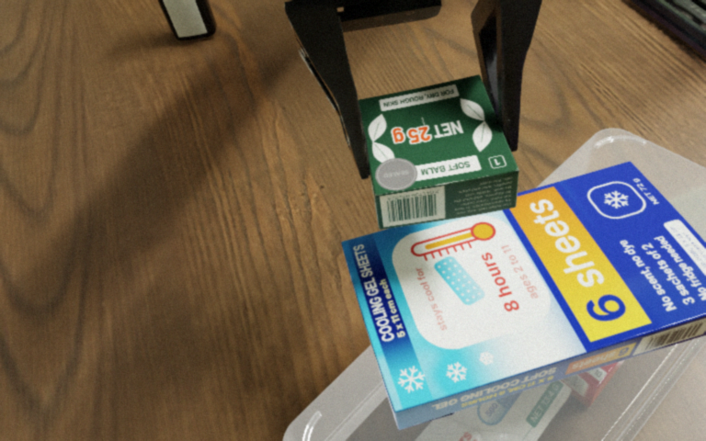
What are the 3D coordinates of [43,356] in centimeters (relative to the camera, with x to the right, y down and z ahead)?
(-23.8, 10.5, 44.4)

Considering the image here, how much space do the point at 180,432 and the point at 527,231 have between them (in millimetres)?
267

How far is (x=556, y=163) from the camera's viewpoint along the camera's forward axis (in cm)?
49.5

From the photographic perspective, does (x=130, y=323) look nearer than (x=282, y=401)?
No

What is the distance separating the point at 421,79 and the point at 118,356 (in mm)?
377

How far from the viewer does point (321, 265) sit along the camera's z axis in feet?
1.517

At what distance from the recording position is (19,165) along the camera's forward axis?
0.581 metres

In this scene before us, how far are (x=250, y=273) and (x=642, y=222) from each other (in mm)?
289

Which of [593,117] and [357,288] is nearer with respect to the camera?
[357,288]

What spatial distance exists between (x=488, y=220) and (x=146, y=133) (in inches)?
15.78

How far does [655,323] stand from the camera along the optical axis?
26.1 cm

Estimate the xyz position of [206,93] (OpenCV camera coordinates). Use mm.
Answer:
(-155, -135, 613)

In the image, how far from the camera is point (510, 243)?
0.304 meters

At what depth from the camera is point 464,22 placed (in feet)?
2.067

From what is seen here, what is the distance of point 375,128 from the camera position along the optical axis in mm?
267

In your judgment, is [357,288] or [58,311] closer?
[357,288]

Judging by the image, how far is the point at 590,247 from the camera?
29.4 cm
